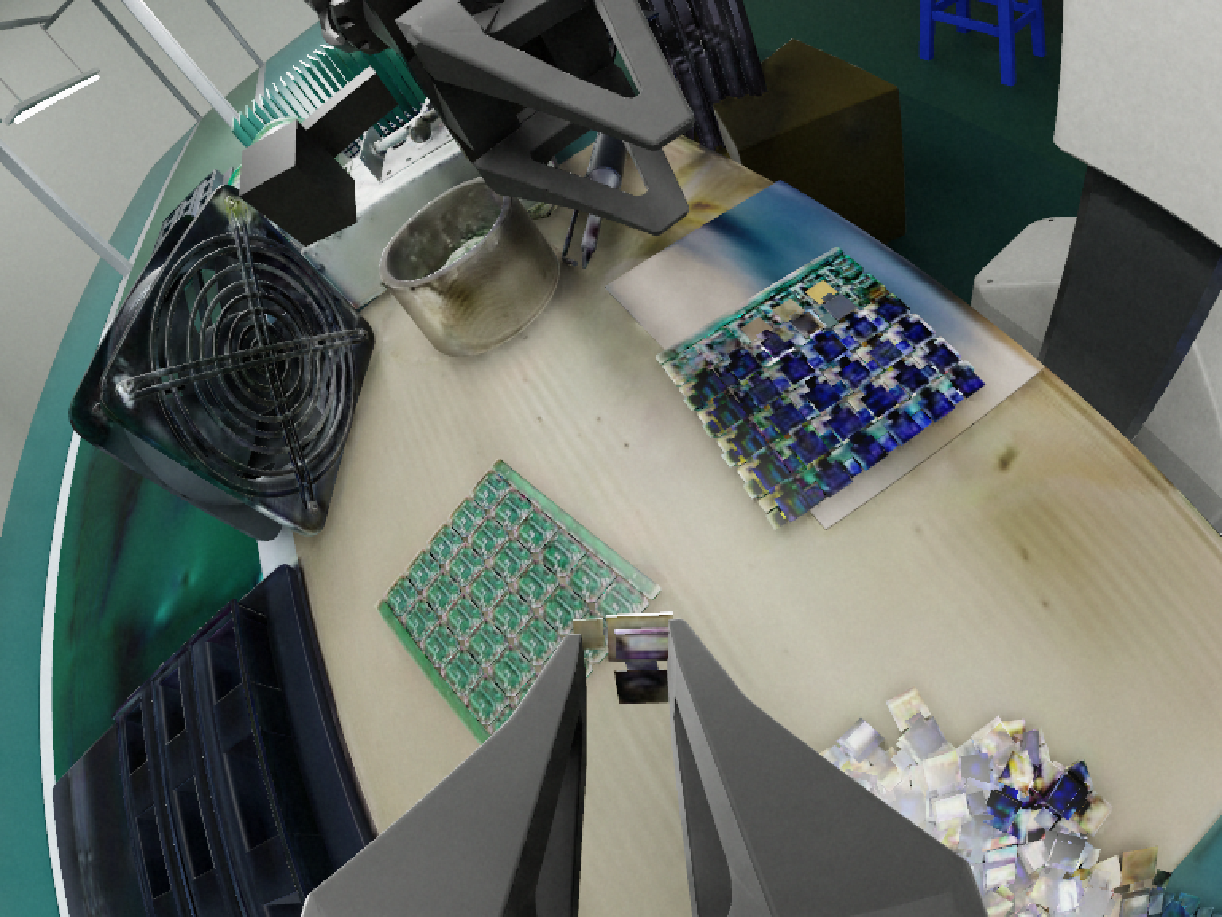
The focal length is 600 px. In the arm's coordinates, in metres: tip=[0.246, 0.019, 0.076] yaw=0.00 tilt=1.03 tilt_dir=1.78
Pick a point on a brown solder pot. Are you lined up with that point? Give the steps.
Brown solder pot: pixel (494, 311)
Where the gripper would land, going straight down: (730, 704)
Gap right in the picture ≈ -0.102 m
Gap up in the picture ≈ 0.213 m
Picture right, in the arm's axes = (cos(yaw), sin(yaw)) = (cos(0.00), sin(0.00)) = (1.000, 0.000)
Picture up, in the arm's axes = (-sin(yaw), cos(yaw)) = (0.000, 1.000)
Move = gap right * picture right + gap up * picture up = -0.102 * (1.000, 0.000) + 0.213 * (0.000, 1.000) = (-0.102, 0.213) m
New position = tip + move = (0.246, 0.019) + (-0.102, 0.213) = (0.144, 0.232) m
Length of the move = sqrt((-0.102)^2 + 0.213^2) = 0.236 m
Lined up (within 0.02 m)? 0.236 >= 0.02, so no
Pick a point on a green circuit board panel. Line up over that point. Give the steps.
Green circuit board panel: pixel (433, 637)
Where the gripper would land, going straight down: (730, 704)
Gap right in the picture ≈ -0.134 m
Gap up in the picture ≈ 0.039 m
Picture right, in the arm's axes = (cos(yaw), sin(yaw)) = (cos(0.00), sin(0.00)) = (1.000, 0.000)
Picture up, in the arm's axes = (-sin(yaw), cos(yaw)) = (0.000, 1.000)
Move = gap right * picture right + gap up * picture up = -0.134 * (1.000, 0.000) + 0.039 * (0.000, 1.000) = (-0.134, 0.039) m
New position = tip + move = (0.246, 0.019) + (-0.134, 0.039) = (0.112, 0.058) m
Length of the move = sqrt((-0.134)^2 + 0.039^2) = 0.140 m
Already lined up (within 0.02 m)? 0.140 >= 0.02, so no
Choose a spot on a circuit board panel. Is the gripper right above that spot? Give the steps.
Circuit board panel: pixel (804, 366)
Where the gripper would land, going straight down: (730, 704)
Gap right in the picture ≈ 0.052 m
Gap up in the picture ≈ 0.138 m
Picture right, in the arm's axes = (cos(yaw), sin(yaw)) = (cos(0.00), sin(0.00)) = (1.000, 0.000)
Picture up, in the arm's axes = (-sin(yaw), cos(yaw)) = (0.000, 1.000)
Move = gap right * picture right + gap up * picture up = 0.052 * (1.000, 0.000) + 0.138 * (0.000, 1.000) = (0.052, 0.138) m
New position = tip + move = (0.246, 0.019) + (0.052, 0.138) = (0.298, 0.157) m
Length of the move = sqrt(0.052^2 + 0.138^2) = 0.147 m
Lined up (within 0.02 m)? 0.147 >= 0.02, so no
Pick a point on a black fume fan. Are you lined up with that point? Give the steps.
Black fume fan: pixel (217, 430)
Where the gripper would land, going straight down: (730, 704)
Gap right in the picture ≈ -0.247 m
Gap up in the picture ≈ 0.138 m
Picture right, in the arm's axes = (cos(yaw), sin(yaw)) = (cos(0.00), sin(0.00)) = (1.000, 0.000)
Picture up, in the arm's axes = (-sin(yaw), cos(yaw)) = (0.000, 1.000)
Move = gap right * picture right + gap up * picture up = -0.247 * (1.000, 0.000) + 0.138 * (0.000, 1.000) = (-0.247, 0.138) m
New position = tip + move = (0.246, 0.019) + (-0.247, 0.138) = (-0.001, 0.157) m
Length of the move = sqrt((-0.247)^2 + 0.138^2) = 0.283 m
Lined up (within 0.02 m)? 0.283 >= 0.02, so no
